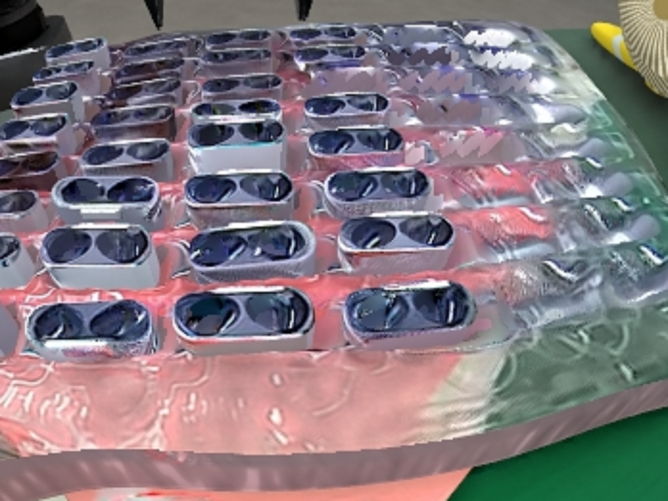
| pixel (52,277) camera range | 20.2 cm |
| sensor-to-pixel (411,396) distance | 18.4 cm |
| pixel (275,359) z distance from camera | 18.8 cm |
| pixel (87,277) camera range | 20.0 cm |
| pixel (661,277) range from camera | 24.3 cm |
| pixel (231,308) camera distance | 19.3 cm |
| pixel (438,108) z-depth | 32.2 cm |
